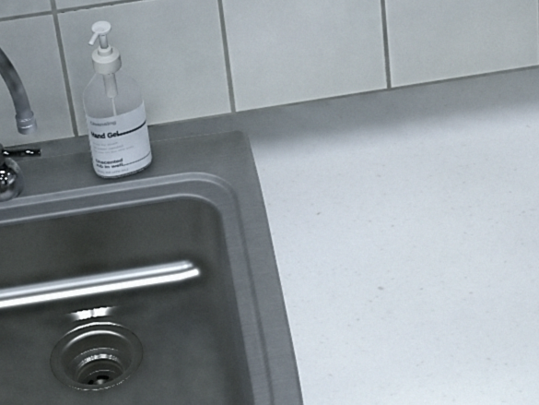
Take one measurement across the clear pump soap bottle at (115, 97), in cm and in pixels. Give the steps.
Actual size ≈ 7.2 cm
Opposite edges: (83, 103), (141, 93)
Apparent size = √((141 - 83)² + (103 - 93)²) = 59 px
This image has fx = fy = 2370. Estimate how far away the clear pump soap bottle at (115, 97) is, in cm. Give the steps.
Distance = focal length × actual size / apparent size = 2370 × 7.2 / 59 = 289.2 cm
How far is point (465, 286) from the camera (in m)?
2.755
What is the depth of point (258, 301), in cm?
275.4
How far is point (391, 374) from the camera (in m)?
2.652
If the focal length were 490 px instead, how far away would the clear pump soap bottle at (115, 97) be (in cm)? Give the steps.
Distance = focal length × actual size / apparent size = 490 × 7.2 / 59 = 59.8 cm
